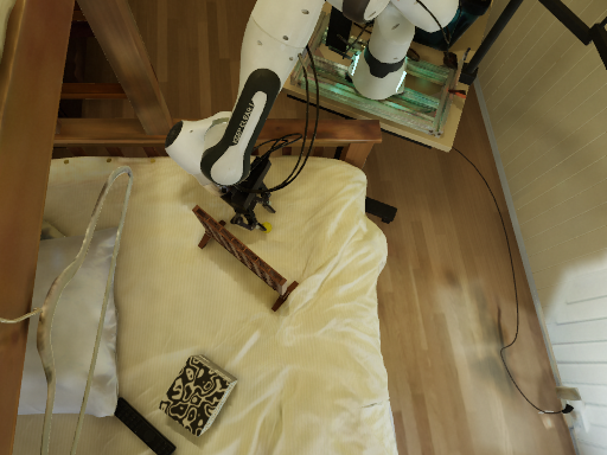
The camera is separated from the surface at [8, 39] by 440 mm.
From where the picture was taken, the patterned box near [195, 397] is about 890 mm away.
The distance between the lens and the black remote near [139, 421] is 941 mm.
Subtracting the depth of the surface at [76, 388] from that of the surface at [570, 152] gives 835 mm.
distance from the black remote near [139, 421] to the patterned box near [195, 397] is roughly 170 mm
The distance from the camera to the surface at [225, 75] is 2253 mm.
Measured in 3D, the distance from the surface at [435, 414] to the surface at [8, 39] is 1896 mm.
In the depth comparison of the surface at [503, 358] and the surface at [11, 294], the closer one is the surface at [11, 294].
